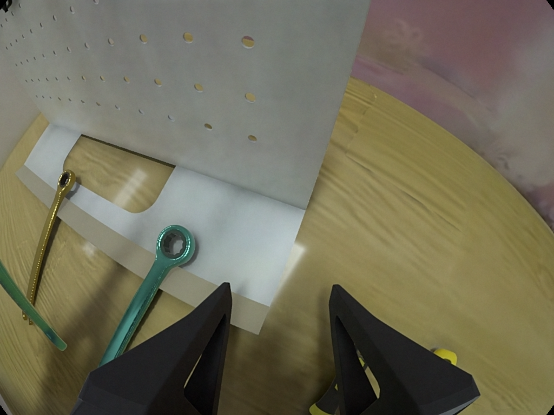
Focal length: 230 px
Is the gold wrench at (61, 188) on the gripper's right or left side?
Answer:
left
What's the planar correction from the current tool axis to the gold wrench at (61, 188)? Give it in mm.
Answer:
198 millimeters to the left, 35 millimeters up
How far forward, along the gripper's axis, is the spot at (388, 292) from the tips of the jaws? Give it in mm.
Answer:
24 millimeters
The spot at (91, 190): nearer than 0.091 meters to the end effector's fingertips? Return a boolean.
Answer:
false
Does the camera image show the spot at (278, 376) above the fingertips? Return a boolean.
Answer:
false
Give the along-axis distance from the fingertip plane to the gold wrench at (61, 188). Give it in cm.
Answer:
6.1 centimeters
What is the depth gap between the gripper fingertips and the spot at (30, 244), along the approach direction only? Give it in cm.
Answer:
3.1 centimeters
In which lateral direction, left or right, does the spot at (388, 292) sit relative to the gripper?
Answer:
right
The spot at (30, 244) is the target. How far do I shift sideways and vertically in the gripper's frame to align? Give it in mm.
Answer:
258 millimeters to the left, 14 millimeters down
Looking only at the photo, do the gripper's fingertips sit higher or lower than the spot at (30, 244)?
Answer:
lower
